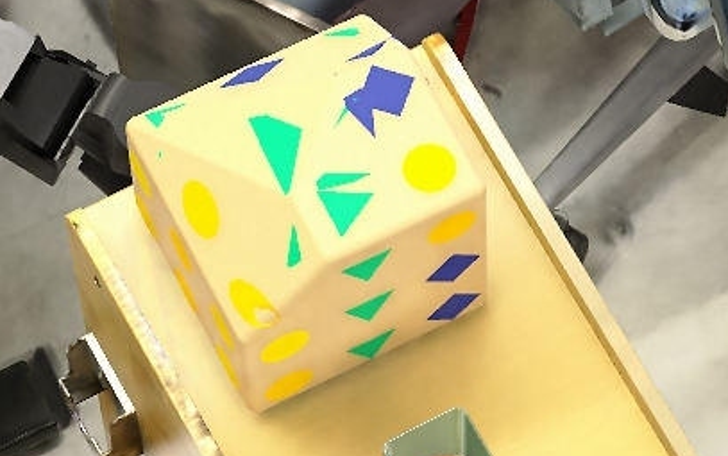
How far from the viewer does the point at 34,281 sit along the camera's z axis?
4.739 metres

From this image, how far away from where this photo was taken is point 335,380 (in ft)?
11.778

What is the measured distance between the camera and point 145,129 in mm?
3533

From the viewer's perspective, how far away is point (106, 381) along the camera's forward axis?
12.471 feet

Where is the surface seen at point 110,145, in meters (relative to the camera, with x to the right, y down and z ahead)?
(-0.175, -0.057, 3.766)

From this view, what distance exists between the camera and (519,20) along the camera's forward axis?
4832 mm

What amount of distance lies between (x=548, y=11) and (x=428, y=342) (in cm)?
126.9

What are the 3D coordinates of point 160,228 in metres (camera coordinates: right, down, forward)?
(-0.134, 0.000, 3.584)

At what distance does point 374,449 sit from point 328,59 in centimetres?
26.0

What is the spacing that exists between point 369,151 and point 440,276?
11.2 cm

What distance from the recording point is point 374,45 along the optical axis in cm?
351.1

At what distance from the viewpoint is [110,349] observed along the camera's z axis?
12.262 feet

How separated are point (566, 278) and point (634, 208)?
1.149 metres

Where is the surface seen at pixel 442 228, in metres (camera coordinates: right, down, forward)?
(0.050, 0.000, 3.461)

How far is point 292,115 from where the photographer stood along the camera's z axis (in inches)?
137.17

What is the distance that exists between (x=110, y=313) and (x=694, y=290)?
1156 mm

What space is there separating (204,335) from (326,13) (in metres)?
1.055

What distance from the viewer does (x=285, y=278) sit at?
135.88 inches
